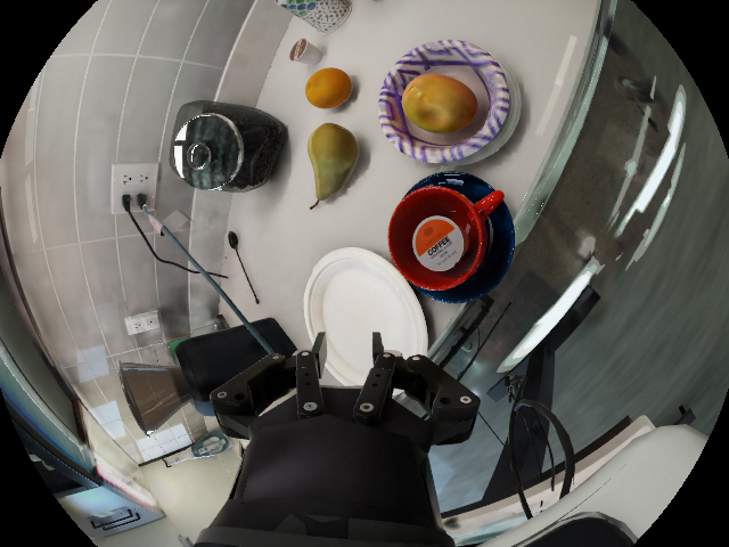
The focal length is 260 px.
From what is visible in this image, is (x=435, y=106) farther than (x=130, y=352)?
No

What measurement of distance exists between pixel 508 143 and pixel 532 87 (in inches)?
2.87

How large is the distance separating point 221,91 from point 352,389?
60.7 centimetres

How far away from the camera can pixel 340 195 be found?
368 mm

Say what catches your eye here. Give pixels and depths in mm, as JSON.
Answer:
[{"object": "orange", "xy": [327, 86], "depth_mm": 292}, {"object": "fruit", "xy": [447, 97], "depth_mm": 188}, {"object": "pear", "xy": [325, 147], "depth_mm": 291}, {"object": "coffee pod", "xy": [302, 49], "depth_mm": 315}]

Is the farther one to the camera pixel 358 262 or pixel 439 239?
pixel 358 262

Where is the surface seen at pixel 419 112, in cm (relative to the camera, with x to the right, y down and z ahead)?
(5.2, -15.2, 21.3)

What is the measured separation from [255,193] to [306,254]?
0.217 m

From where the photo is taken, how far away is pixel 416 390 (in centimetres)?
15.2

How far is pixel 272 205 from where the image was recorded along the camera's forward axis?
1.578ft

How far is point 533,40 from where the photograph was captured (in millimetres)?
162

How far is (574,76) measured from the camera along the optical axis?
5.91 inches

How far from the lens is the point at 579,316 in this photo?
72.0cm

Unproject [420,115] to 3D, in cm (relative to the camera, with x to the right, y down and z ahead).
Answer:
(5.4, -15.1, 21.7)

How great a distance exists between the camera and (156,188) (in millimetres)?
439

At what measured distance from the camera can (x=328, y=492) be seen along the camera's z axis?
4.7cm

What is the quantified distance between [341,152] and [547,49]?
0.277 meters

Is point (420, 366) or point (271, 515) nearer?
point (271, 515)
